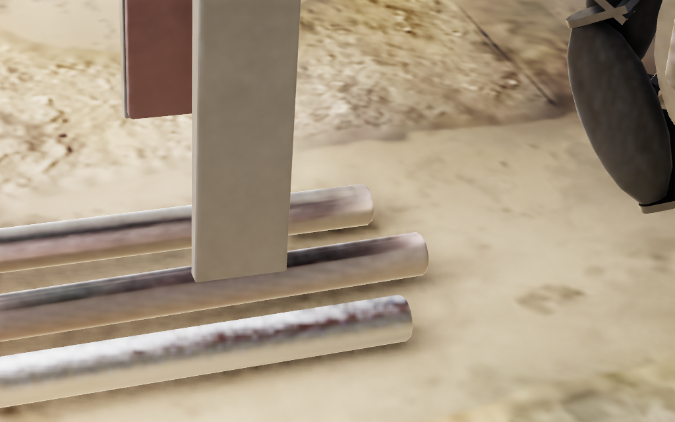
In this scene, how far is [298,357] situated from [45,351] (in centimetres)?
6.4

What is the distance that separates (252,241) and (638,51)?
0.496 feet

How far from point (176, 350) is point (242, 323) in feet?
0.062

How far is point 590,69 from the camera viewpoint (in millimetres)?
423

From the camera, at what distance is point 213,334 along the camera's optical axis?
39.7cm

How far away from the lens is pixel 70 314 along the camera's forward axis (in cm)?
41.0

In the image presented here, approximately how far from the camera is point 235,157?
12.82 inches

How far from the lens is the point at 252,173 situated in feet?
1.079

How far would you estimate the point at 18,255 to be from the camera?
17.12 inches

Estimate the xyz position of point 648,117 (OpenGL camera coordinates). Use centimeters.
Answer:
(8.4, 2.5, -42.6)

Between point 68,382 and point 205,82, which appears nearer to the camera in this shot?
point 205,82

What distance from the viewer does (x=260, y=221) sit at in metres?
0.336

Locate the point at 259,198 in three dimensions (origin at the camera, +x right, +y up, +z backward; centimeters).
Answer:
(-1.6, 0.3, -33.3)

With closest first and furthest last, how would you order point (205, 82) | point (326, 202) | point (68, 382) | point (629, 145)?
point (205, 82) < point (68, 382) < point (629, 145) < point (326, 202)

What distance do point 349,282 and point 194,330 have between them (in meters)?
0.054

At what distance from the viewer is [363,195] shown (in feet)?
1.524

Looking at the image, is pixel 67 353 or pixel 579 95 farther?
pixel 579 95
